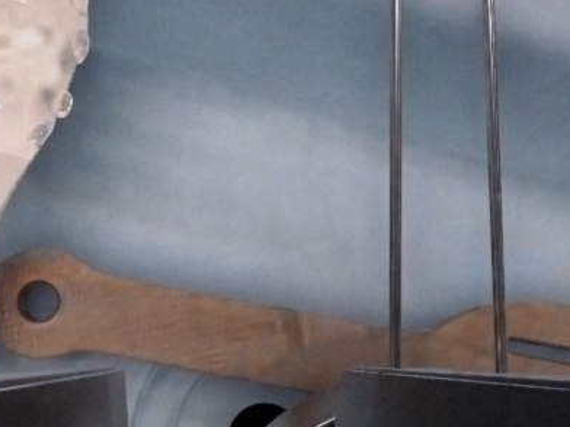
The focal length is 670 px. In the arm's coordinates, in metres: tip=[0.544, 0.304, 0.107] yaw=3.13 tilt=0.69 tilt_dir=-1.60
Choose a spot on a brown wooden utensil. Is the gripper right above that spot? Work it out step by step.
Brown wooden utensil: at (92, 317)
Where the gripper would land: (214, 370)
Offset right in the image: about -0.028 m
Offset up in the image: about 0.013 m
Image right, in the arm's axes = (cos(yaw), sin(yaw)) = (cos(3.13), sin(3.13)) = (-1.000, 0.012)
Image up, in the arm's axes = (-sin(yaw), cos(yaw)) = (-0.012, -1.000)
Move = offset right * image right + offset up * image up = -0.028 * (-1.000, 0.012) + 0.013 * (-0.012, -1.000) = (0.028, -0.013) m
Goal = tip + move = (0.544, 0.304) + (0.028, -0.013) = (0.572, 0.291) m
Distance to move = sqrt(0.028^2 + (-0.013)^2) = 0.031 m
Lined up (within 0.02 m)? 0.031 >= 0.02, so no
